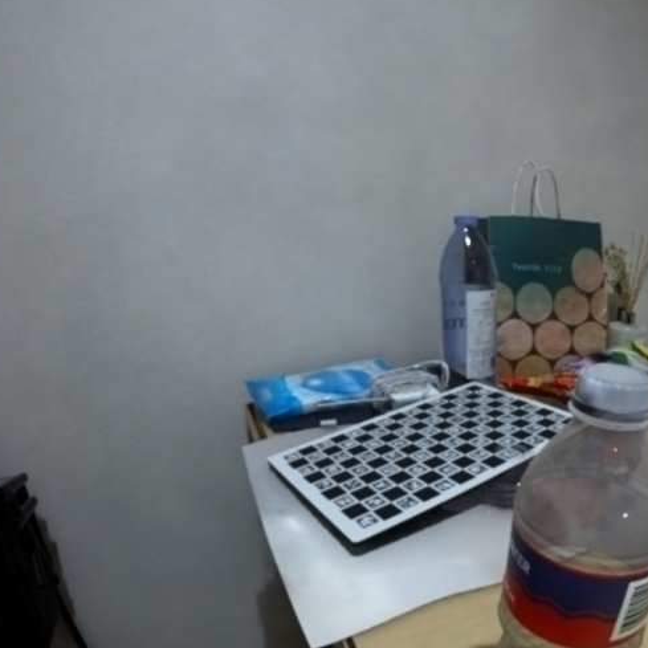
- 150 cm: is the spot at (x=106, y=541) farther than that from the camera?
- No
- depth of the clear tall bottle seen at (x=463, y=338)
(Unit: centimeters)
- 64.0 cm
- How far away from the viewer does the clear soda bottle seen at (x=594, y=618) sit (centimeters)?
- 12.5 cm
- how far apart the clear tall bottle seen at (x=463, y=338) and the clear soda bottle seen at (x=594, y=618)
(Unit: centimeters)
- 52.9 cm
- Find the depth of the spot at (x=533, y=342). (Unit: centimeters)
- 74.9 cm
